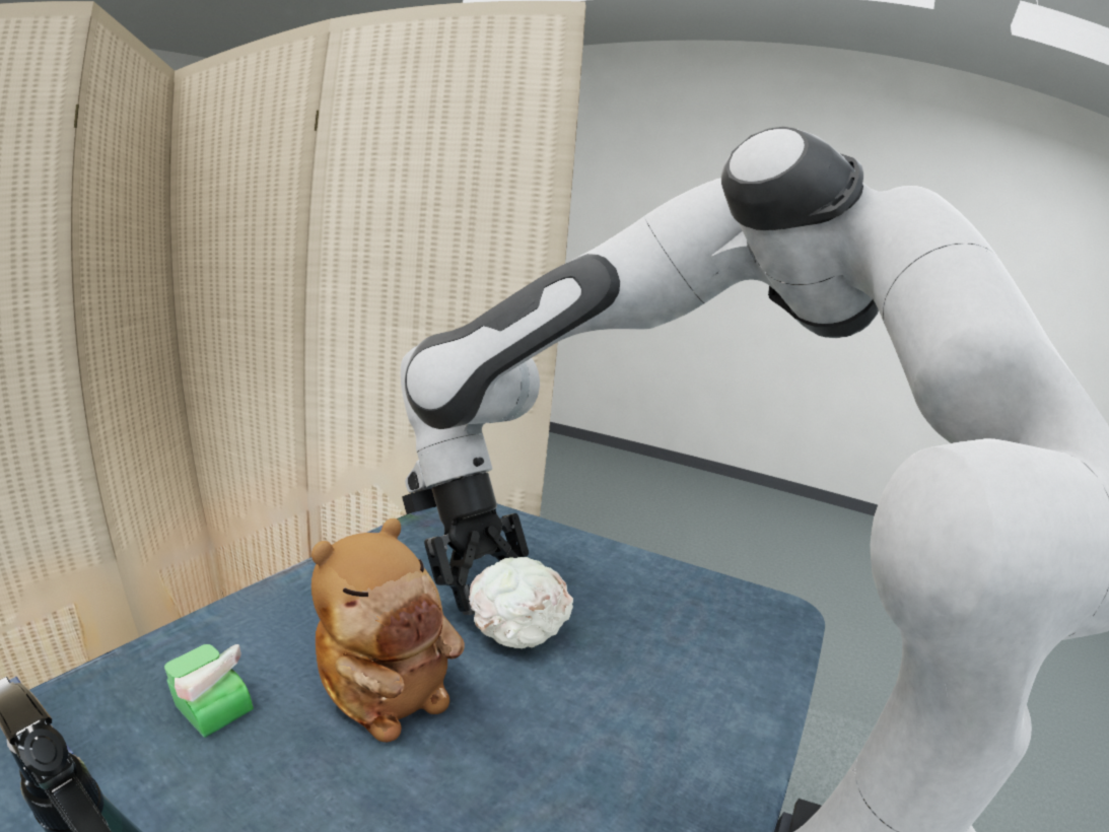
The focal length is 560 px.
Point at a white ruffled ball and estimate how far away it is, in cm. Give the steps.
Location: (536, 598)
Endpoints: (475, 624), (563, 580)
Size in pixels = √((563 - 475)² + (624 - 580)²) = 98 px
Real size ≈ 11.9 cm
Distance = focal length × real size / size in pixels = 560 × 11.9 / 98 = 68.0 cm
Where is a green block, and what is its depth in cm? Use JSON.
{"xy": [203, 714], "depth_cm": 45.4}
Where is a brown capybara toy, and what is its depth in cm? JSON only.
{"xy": [382, 661], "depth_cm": 48.2}
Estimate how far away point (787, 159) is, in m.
0.335
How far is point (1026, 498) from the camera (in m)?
0.171
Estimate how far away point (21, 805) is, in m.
0.310
